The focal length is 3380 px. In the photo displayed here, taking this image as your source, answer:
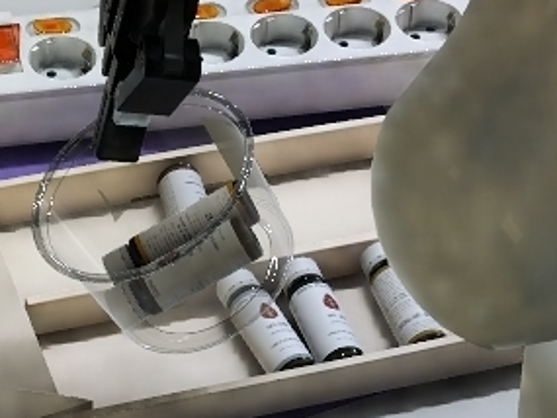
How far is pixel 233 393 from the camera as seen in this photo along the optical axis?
170.8cm

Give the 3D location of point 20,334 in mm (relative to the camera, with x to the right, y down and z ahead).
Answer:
(-132, 64, 1726)

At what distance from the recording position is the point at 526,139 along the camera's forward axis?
111.6cm

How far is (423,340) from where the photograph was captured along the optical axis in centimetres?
173.9

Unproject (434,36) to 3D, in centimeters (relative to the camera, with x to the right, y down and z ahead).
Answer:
(8.9, -9.9, 193.3)

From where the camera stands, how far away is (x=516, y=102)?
1.119 m

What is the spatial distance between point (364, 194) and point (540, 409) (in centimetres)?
59.6

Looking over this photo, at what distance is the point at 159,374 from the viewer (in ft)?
5.723

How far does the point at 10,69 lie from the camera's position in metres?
1.869

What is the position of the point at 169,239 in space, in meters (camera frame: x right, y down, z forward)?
(-0.054, 0.015, 1.659)

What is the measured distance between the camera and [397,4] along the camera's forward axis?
1.923 m

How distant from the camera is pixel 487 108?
1.123m

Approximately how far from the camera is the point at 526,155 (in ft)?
3.660
